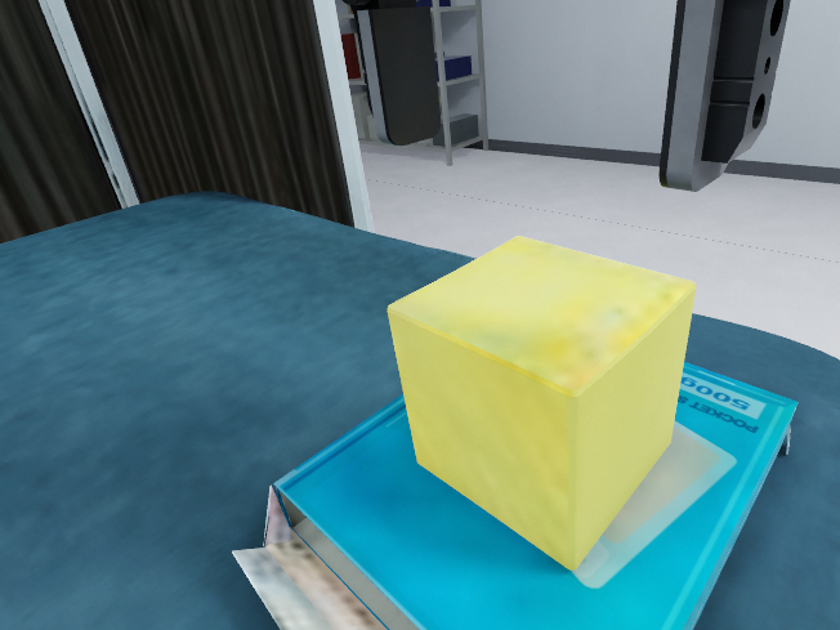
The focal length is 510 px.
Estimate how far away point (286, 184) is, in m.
0.919
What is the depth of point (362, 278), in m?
0.401
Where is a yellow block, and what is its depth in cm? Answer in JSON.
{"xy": [528, 387], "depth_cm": 13.1}
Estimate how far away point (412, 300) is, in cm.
16.3
